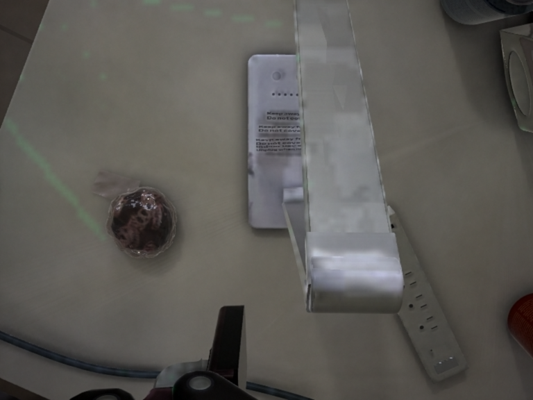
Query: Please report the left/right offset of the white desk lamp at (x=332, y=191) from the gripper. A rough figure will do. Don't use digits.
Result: left one centimetre
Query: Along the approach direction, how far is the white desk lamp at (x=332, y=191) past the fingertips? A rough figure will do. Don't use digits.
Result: six centimetres
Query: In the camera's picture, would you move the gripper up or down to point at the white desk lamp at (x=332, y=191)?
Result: up
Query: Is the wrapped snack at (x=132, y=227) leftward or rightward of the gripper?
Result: left
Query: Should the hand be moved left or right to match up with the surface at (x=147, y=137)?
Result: left
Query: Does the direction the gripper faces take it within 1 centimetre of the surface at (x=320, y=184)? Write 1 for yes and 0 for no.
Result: 0
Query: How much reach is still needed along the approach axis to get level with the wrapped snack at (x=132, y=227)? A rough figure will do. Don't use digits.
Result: thirty-seven centimetres
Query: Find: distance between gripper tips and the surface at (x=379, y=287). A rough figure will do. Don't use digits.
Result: two centimetres
